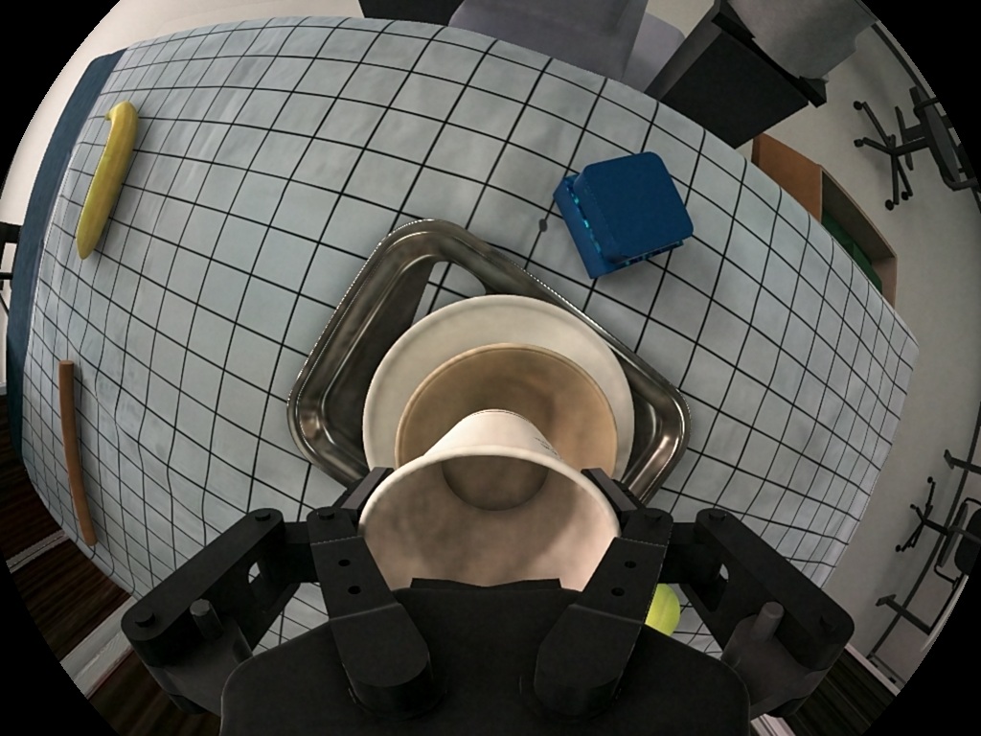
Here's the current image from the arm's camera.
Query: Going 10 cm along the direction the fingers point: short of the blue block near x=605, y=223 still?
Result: no
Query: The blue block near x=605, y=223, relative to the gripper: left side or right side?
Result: right
